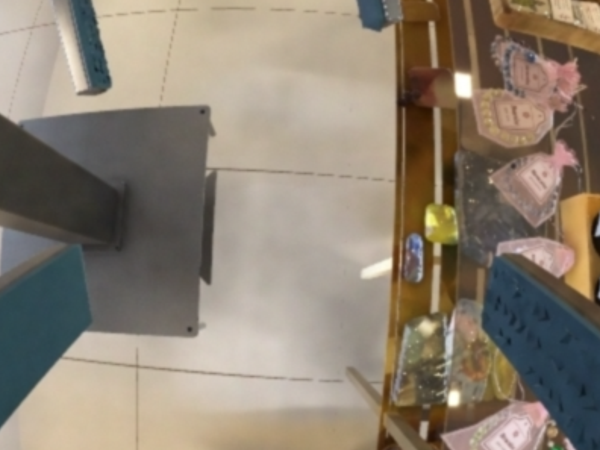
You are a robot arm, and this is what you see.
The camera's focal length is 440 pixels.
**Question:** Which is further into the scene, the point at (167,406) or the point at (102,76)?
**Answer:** the point at (167,406)

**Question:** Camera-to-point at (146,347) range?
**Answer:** 124 centimeters

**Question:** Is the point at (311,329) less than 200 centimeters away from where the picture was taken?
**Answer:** yep

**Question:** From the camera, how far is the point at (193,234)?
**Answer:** 101 centimeters

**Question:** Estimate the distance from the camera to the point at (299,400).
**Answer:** 123 centimeters

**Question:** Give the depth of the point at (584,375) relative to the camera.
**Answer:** 6 centimeters

